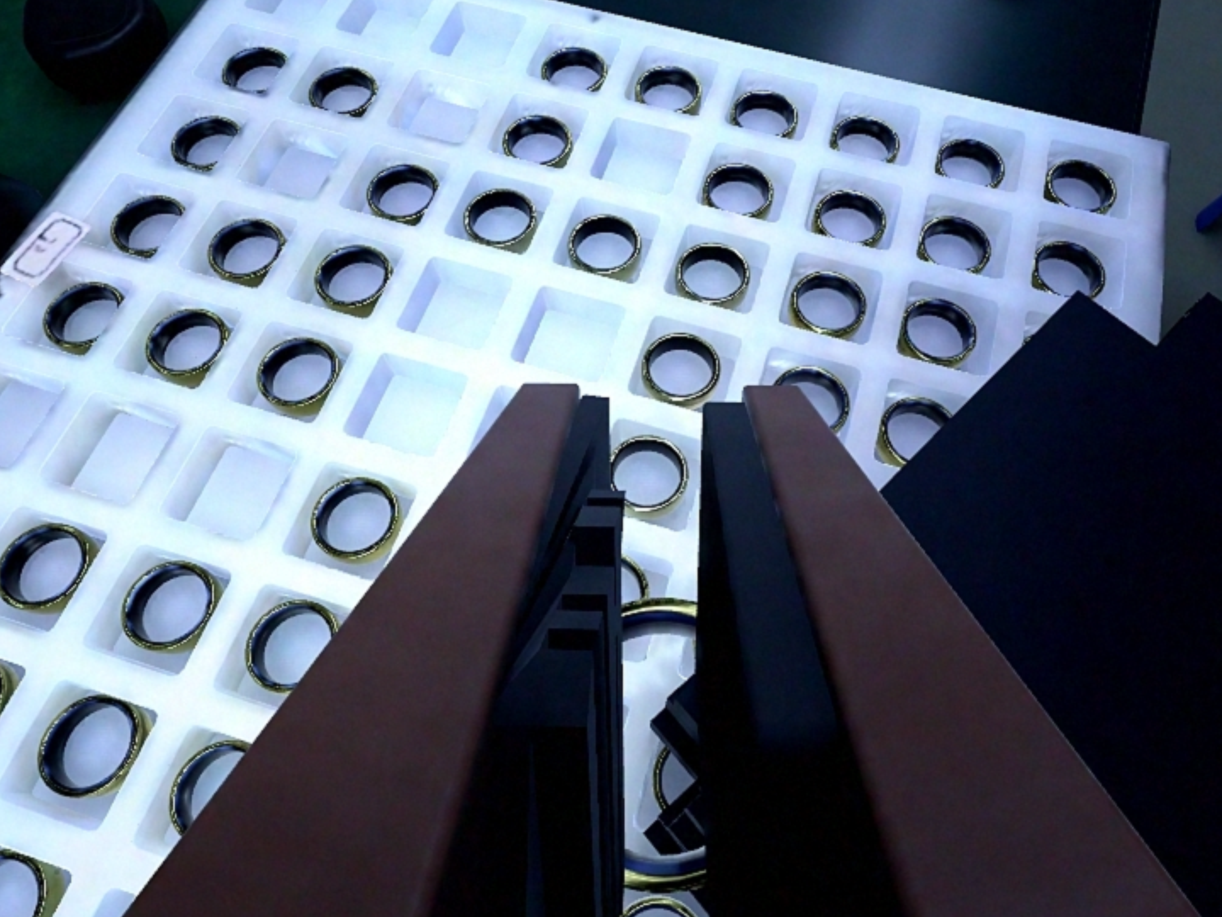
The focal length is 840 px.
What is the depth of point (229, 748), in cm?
20.1
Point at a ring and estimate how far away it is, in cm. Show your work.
Pixel: (627, 231)
Endpoints: (570, 236), (641, 254)
Size in the image = √((641 − 570)² + (254 − 236)²) = 73 px
Physical size ≈ 2.3 cm
Distance from the camera = focal length × physical size ÷ size in the image = 840 × 2.3 ÷ 73 = 26.5 cm
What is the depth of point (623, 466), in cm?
24.2
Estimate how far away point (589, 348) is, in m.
0.258
